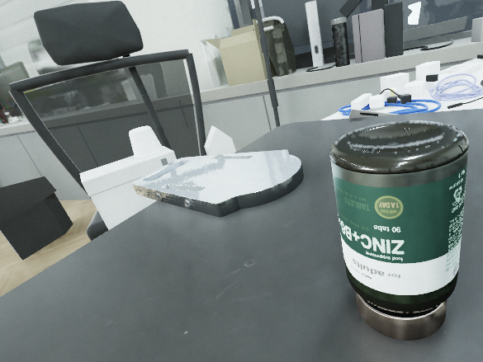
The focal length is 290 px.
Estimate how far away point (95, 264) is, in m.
0.312
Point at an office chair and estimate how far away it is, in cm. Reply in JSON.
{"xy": [86, 102], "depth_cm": 96.5}
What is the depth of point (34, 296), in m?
0.281
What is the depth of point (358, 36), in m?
1.452
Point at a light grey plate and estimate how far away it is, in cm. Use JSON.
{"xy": [238, 178], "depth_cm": 40.2}
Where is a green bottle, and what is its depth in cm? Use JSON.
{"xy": [410, 203], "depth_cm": 12.3}
